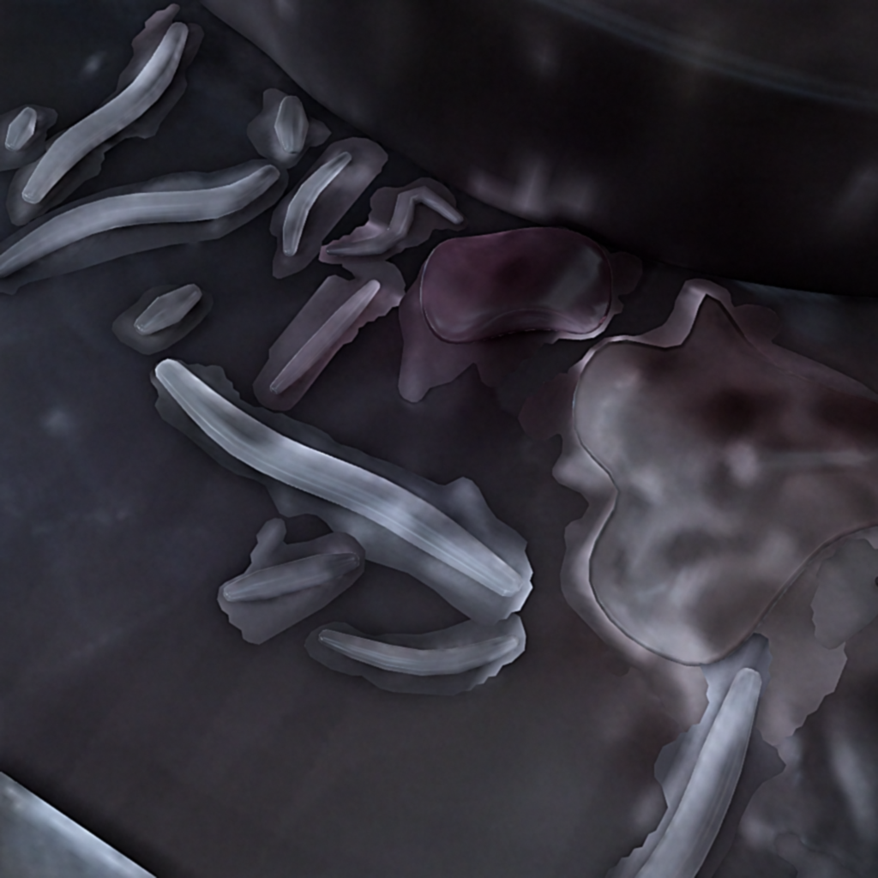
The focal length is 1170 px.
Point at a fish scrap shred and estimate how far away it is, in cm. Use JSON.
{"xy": [491, 581], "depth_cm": 20.6}
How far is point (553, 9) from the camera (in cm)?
20.9
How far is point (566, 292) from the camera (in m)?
0.24
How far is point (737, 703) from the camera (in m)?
0.20
